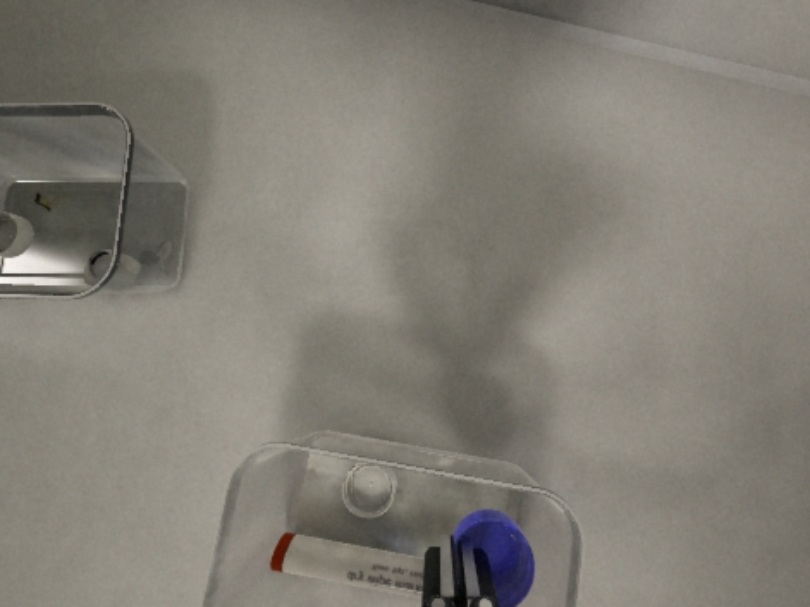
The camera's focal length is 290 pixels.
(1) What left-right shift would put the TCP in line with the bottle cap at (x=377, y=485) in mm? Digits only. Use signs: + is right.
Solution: -47
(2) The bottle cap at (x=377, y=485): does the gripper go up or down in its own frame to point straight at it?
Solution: up
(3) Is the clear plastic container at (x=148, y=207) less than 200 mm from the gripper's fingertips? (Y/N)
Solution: N
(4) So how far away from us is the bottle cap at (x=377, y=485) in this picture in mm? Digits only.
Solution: 185
